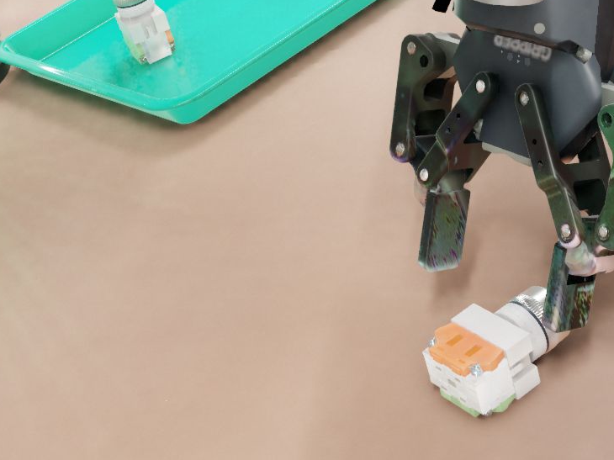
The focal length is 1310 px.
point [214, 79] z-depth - 85.8 cm
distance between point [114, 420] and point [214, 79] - 29.3 cm
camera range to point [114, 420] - 63.9 cm
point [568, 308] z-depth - 53.9 cm
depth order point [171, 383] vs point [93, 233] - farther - Point [93, 233]
